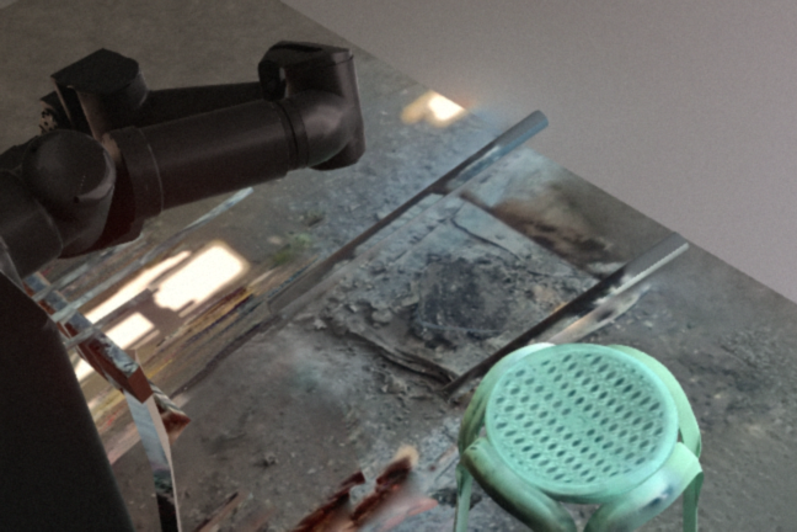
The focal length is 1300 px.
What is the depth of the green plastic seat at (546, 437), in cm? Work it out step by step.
Actual size ≈ 35.4 cm
Edges: (457, 437), (700, 437)
Size in pixels = 700 − 457 = 243 px
Distance = focal length × actual size ÷ size in pixels = 1300 × 35.4 ÷ 243 = 189.4 cm
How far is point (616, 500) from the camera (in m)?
1.75
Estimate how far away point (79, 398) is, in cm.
98.4
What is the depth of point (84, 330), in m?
1.64
